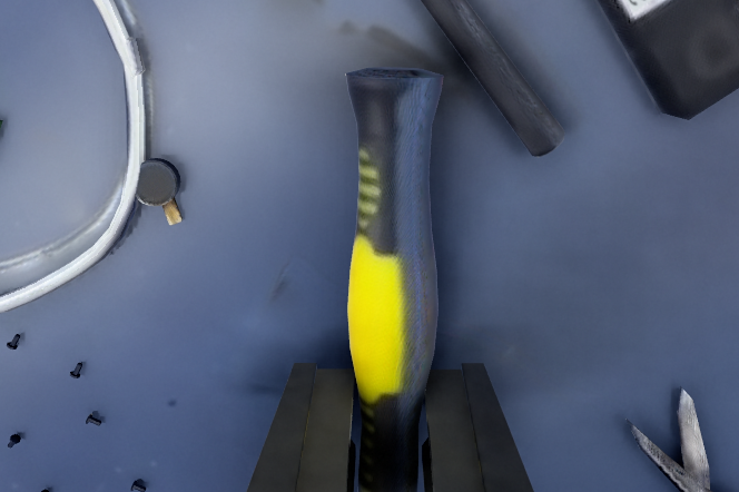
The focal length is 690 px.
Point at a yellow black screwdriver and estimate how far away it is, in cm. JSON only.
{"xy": [397, 121], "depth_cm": 11.5}
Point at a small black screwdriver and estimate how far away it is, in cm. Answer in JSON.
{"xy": [484, 48], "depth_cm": 13.5}
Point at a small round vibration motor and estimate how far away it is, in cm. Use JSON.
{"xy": [164, 180], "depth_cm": 14.5}
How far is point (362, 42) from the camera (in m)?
0.143
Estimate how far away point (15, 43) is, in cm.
14.2
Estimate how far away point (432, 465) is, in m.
0.111
